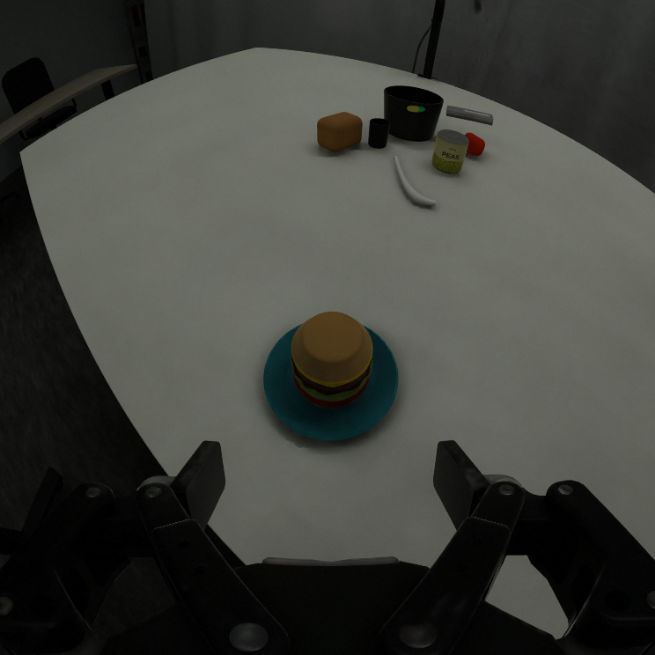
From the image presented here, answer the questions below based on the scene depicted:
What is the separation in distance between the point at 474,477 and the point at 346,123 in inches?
17.56

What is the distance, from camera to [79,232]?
1.166 ft

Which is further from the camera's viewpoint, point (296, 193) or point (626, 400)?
point (296, 193)

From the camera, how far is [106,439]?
3.195 feet

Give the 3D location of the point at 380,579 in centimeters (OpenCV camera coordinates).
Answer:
(1.1, 5.1, 5.5)

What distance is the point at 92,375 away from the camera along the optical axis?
1.108m

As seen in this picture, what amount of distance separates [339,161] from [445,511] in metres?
0.418

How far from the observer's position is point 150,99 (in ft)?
2.188

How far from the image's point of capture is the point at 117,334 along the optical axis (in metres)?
0.269

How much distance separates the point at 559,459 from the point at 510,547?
0.188m

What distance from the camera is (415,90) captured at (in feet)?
1.489

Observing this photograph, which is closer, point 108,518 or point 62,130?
point 108,518

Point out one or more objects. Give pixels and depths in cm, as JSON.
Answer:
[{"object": "black pot", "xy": [408, 106], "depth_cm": 41.1}, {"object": "black beaker", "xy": [383, 128], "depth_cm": 41.2}, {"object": "toy burger", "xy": [323, 347], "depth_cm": 18.9}, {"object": "toy loaf", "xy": [331, 127], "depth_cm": 39.6}, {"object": "can", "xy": [445, 154], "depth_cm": 38.7}]

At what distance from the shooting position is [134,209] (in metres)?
0.373

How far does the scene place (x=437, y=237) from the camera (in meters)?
0.336

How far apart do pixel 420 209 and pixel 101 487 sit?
380 millimetres

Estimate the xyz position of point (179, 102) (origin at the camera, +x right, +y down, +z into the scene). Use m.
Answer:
(-0.345, -0.522, 0.615)

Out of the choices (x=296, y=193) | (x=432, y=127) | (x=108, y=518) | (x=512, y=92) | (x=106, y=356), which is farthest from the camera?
(x=512, y=92)
